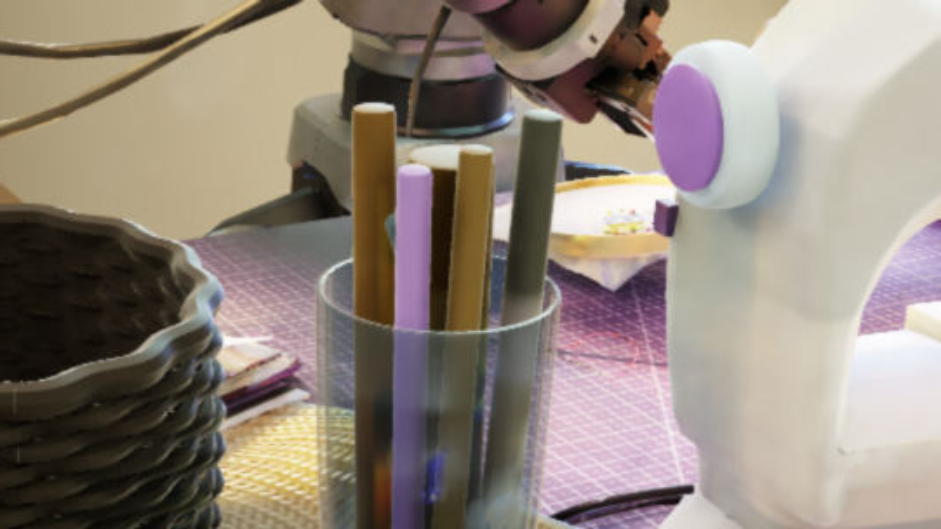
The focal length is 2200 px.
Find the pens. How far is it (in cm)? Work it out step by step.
Position in the image: (399, 230)
Endpoints: (353, 217), (493, 217)
Size in pixels = 493 − 353 = 140 px
True size ≈ 3.9 cm
Depth = focal length × true size ÷ size in pixels = 2200 × 3.9 ÷ 140 = 61.3 cm
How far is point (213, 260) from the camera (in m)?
0.97
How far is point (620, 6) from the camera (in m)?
0.84
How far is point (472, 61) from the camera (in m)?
1.14
